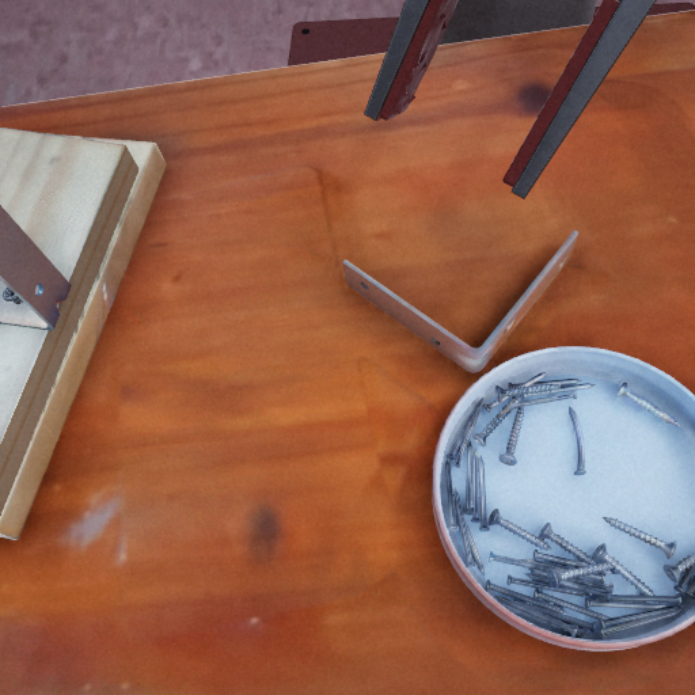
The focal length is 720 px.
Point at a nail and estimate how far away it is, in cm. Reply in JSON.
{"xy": [623, 597], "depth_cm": 22.0}
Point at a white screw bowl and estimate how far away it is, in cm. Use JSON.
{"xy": [621, 455], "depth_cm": 24.1}
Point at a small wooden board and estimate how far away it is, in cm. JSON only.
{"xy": [52, 409], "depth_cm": 26.0}
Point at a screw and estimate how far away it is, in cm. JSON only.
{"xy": [534, 540], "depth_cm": 22.9}
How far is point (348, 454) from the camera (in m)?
0.25
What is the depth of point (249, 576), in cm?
23.9
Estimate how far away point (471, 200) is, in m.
0.29
